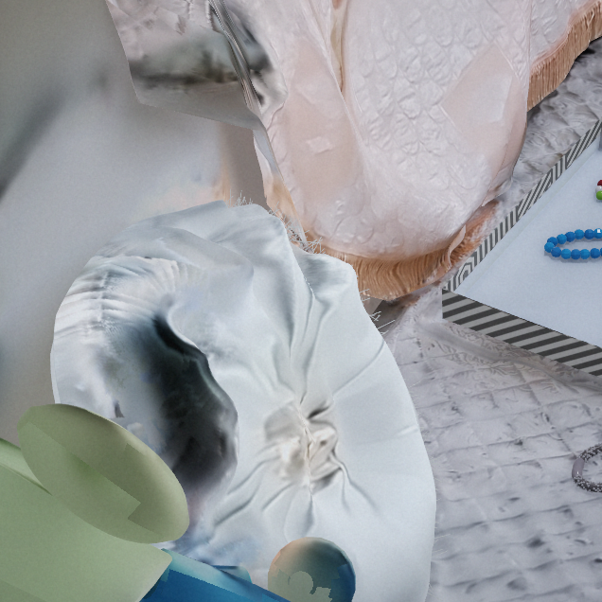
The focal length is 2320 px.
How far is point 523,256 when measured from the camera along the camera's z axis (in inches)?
89.57

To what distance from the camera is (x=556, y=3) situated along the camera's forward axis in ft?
7.849

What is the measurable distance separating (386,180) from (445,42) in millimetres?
170

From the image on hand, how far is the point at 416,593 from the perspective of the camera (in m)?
1.859

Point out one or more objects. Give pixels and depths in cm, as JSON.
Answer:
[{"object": "blue beaded bracelet", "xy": [578, 234], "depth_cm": 228.7}, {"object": "grey crystal-covered bangle", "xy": [591, 452], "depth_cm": 205.2}]

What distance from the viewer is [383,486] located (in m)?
1.857

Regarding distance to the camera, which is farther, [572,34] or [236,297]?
[572,34]

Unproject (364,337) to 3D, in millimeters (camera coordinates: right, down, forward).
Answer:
(52, 30, 1905)

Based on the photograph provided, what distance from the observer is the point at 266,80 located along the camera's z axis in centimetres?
189.8

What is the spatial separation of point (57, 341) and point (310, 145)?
0.391 m

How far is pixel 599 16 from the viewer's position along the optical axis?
249.0 centimetres

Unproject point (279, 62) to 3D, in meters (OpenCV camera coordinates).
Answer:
(-0.018, -0.197, 1.918)

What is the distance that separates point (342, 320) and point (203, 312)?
169mm

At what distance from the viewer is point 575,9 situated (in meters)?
2.452

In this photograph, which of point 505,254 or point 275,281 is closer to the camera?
point 275,281

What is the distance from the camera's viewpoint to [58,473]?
1.444 meters

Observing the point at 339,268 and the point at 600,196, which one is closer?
the point at 339,268

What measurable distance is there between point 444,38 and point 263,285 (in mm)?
511
